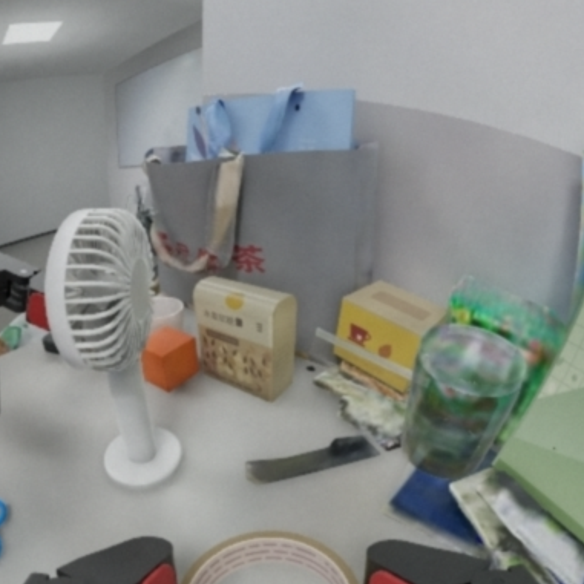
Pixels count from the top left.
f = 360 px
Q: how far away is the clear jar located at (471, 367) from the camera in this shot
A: It's roughly 23.7 centimetres from the lens.
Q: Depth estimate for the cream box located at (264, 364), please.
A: 34.9 centimetres from the camera.
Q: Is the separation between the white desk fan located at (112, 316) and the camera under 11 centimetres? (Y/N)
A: N
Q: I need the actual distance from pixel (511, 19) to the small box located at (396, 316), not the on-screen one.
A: The distance is about 38.1 centimetres.
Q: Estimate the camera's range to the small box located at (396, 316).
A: Its depth is about 34.2 centimetres.
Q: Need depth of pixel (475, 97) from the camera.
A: Pixel (475, 97) sits about 35.5 centimetres away.
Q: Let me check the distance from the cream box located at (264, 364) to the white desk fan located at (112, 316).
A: Close to 17.6 centimetres.
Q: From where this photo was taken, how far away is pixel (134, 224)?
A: Close to 21.5 centimetres.
